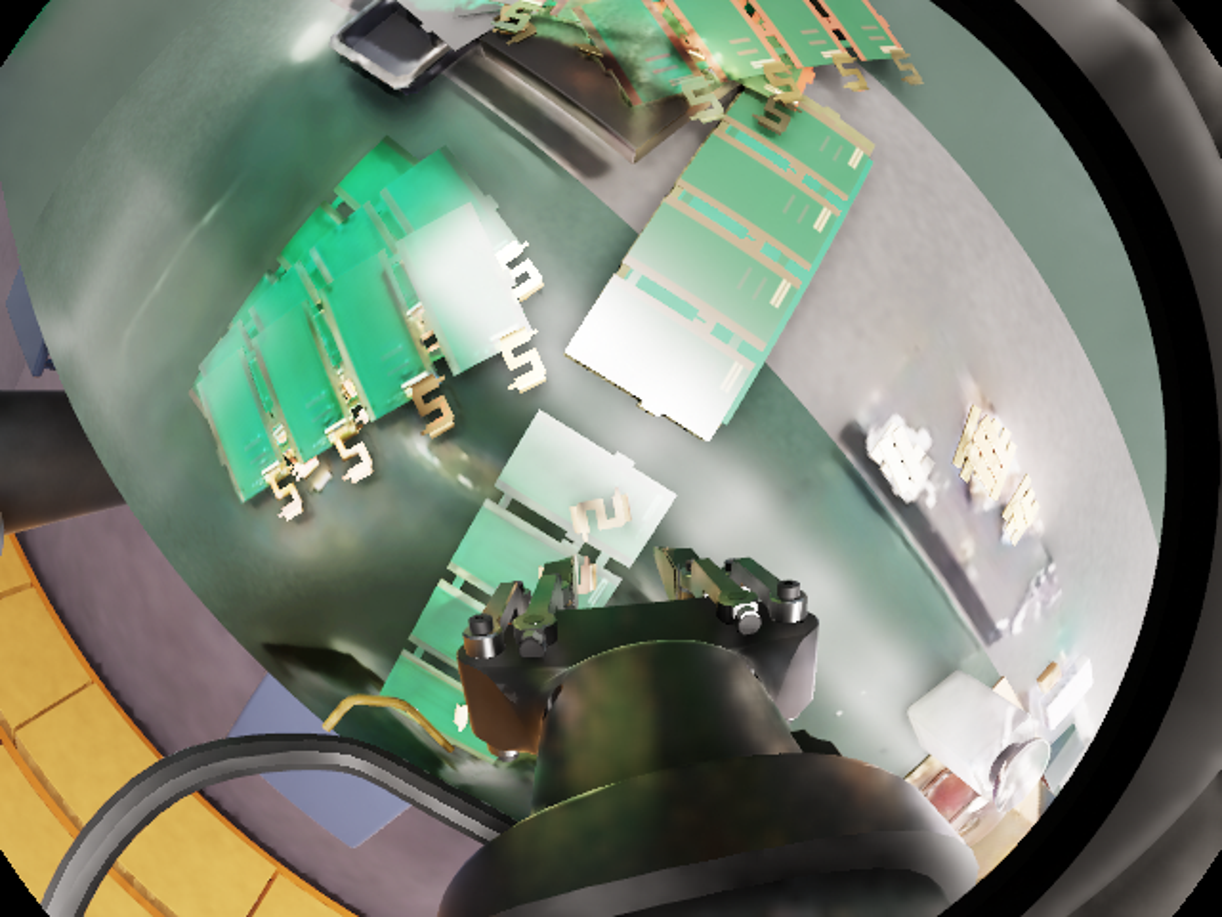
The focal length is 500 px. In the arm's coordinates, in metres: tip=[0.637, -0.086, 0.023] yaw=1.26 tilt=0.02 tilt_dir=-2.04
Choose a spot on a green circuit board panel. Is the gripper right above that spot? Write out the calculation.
Green circuit board panel: at (560, 476)
Where the gripper would land: (614, 547)
Offset right in the image ≈ -0.024 m
Offset up in the image ≈ 0.039 m
Image right, in the arm's axes = (cos(yaw), sin(yaw)) = (cos(1.26), sin(1.26)) = (0.306, 0.952)
Image up, in the arm's axes = (-sin(yaw), cos(yaw)) = (-0.952, 0.306)
Move = offset right × image right + offset up × image up = -0.024 × (0.306, 0.952) + 0.039 × (-0.952, 0.306) = (-0.044, -0.011) m
Target = tip + move = (0.637, -0.086) + (-0.044, -0.011) = (0.593, -0.097) m
Length of the move = √((-0.044)² + (-0.011)²) = 0.045 m
Lined up (within 0.02 m)? 0.045 ≥ 0.02, so no
